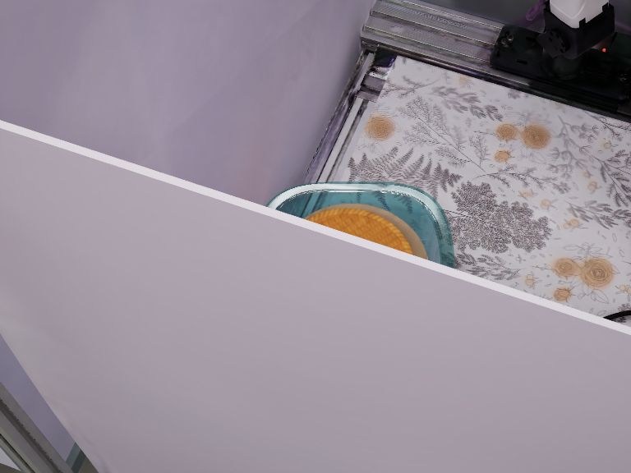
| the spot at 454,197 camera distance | 186 centimetres |
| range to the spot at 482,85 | 194 centimetres |
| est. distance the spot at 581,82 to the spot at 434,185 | 26 centimetres |
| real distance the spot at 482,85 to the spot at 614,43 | 20 centimetres |
